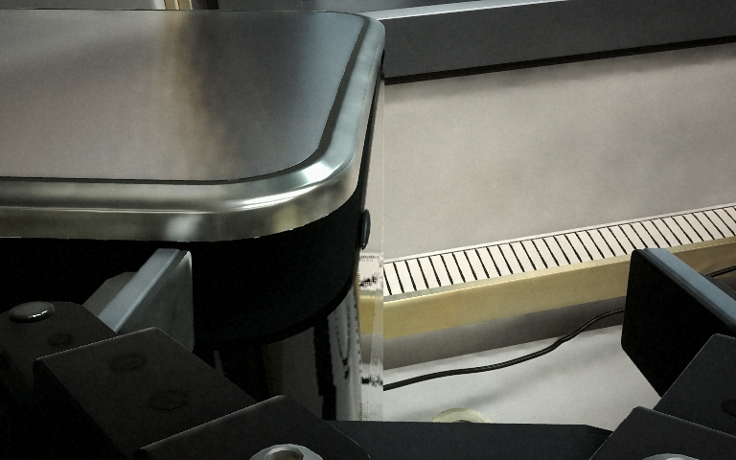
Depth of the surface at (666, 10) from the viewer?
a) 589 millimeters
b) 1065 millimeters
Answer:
a
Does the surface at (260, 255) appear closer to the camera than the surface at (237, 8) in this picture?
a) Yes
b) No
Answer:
a
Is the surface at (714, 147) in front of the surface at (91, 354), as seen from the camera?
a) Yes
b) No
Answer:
b
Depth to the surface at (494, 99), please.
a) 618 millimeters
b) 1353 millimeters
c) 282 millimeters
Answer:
a
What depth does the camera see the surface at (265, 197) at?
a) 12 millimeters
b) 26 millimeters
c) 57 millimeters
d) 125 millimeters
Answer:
d
